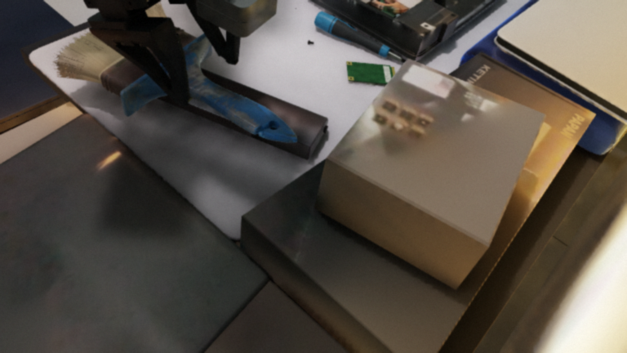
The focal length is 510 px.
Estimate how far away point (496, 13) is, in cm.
63.7
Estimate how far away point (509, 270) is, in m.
0.40
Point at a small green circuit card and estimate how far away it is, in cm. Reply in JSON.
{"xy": [357, 75], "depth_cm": 51.6}
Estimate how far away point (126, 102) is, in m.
0.41
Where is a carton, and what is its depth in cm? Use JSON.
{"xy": [414, 135], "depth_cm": 33.7}
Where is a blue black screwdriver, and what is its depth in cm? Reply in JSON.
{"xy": [331, 22], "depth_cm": 54.7}
